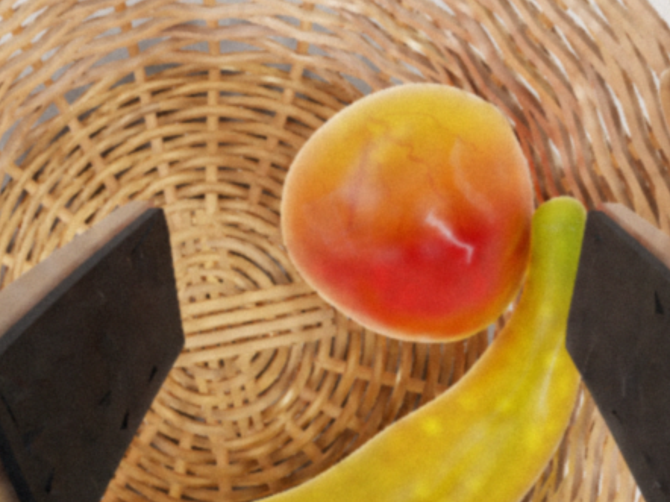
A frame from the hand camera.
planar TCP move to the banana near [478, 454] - right: 21 mm and down: 44 mm
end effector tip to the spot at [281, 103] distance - 91 mm
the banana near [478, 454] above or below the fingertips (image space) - below
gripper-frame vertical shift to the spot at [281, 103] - up: 17 mm
